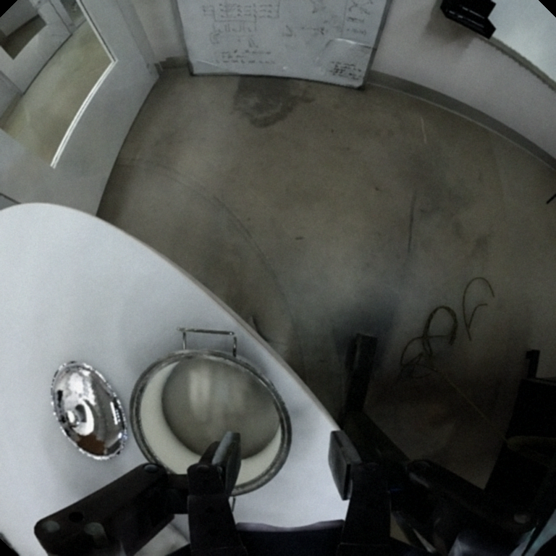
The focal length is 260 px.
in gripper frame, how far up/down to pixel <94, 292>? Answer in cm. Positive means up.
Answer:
+8.6
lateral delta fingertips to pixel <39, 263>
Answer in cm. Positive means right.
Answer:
-23.7
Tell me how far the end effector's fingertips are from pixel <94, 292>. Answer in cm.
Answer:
18.2
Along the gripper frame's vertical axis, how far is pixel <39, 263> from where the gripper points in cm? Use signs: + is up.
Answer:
+11.3
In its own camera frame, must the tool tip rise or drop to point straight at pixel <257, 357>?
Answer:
up
